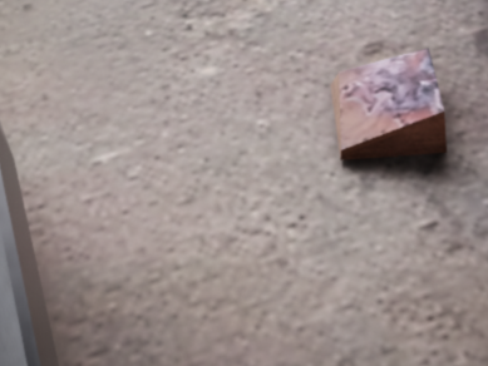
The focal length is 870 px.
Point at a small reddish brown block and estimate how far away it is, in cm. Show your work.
Position in the image: (375, 112)
Edges: (333, 114), (441, 99)
Span in the image = √((441 − 333)² + (114 − 99)²) = 109 px
True span ≈ 6.6 cm
Distance from the camera = focal length × true span / span in the image = 870 × 6.6 / 109 = 52.7 cm
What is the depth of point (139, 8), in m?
0.587
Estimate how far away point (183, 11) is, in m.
0.584
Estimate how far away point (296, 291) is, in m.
0.468
